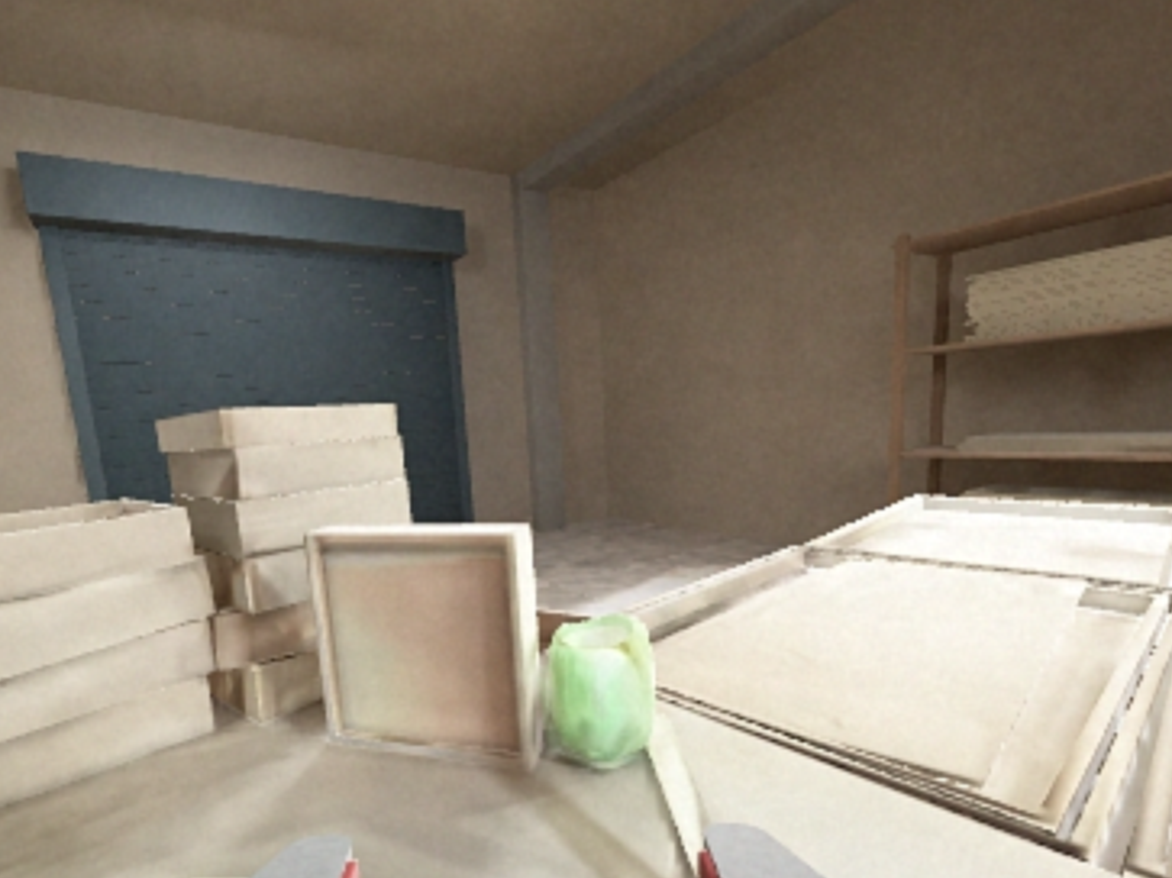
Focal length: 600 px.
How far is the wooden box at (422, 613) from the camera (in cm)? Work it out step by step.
Physical size ≈ 20.8 cm
Endpoints: (417, 526), (432, 755)
Apparent size = √((432 − 417)² + (755 − 526)²) = 229 px
Distance from the camera = focal length × physical size ÷ apparent size = 600 × 20.8 ÷ 229 = 54.5 cm
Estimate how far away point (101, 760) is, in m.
0.549
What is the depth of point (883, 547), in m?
1.289
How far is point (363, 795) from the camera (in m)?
0.484
